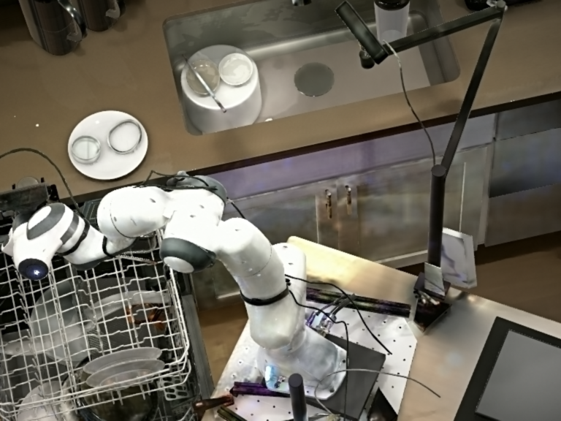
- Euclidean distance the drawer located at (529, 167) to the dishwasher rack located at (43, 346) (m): 1.39
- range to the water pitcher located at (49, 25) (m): 4.55
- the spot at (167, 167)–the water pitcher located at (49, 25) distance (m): 0.47
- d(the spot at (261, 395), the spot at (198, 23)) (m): 1.04
